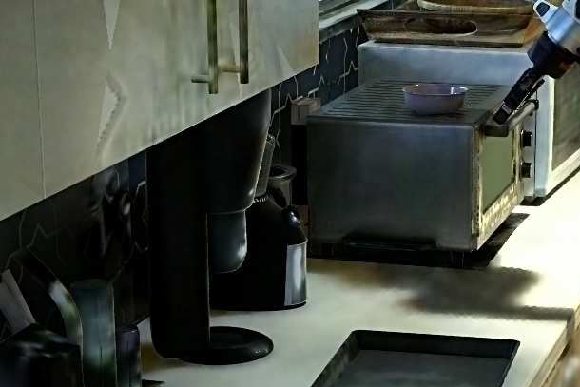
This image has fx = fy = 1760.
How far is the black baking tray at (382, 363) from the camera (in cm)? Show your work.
True span ≈ 25.3 cm
Edge pixels: (324, 368), (503, 381)
Span in the image = sqrt((503 - 324)^2 + (381 - 368)^2) = 179 px
Depth = focal length * true span / span in the image = 1760 * 25.3 / 179 = 248.8 cm
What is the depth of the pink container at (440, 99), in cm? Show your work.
True span ≈ 10.4 cm
Edge pixels: (405, 99), (464, 99)
Span in the image = 464 - 405 = 59 px
Depth = focal length * true span / span in the image = 1760 * 10.4 / 59 = 310.2 cm
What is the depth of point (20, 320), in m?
2.29
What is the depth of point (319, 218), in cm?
310.4
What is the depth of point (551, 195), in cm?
360.0
